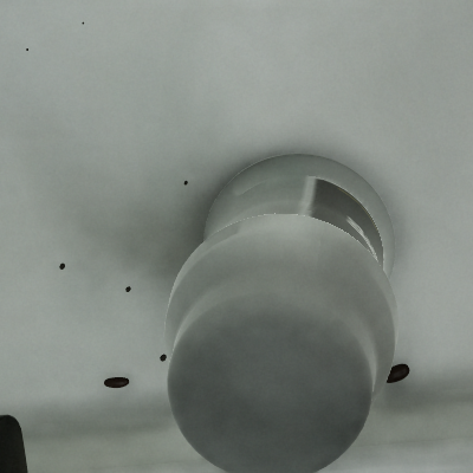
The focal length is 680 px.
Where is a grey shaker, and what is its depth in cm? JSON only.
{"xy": [318, 270], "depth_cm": 9.8}
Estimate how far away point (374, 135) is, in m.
0.151
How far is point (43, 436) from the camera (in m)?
0.166
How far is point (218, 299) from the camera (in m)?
0.092
